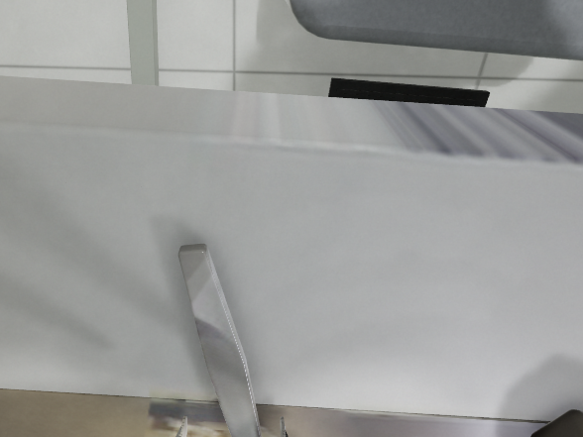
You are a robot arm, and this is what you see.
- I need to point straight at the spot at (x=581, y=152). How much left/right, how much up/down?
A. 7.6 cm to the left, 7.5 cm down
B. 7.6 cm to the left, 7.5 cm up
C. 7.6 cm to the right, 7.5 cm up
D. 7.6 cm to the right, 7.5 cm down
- C
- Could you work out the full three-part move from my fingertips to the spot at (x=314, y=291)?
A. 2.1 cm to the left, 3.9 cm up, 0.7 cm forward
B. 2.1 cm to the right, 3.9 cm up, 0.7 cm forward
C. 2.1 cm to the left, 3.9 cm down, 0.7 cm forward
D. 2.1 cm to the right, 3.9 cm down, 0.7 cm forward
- B
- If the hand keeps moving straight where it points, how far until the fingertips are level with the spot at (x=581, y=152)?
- 0.7 cm
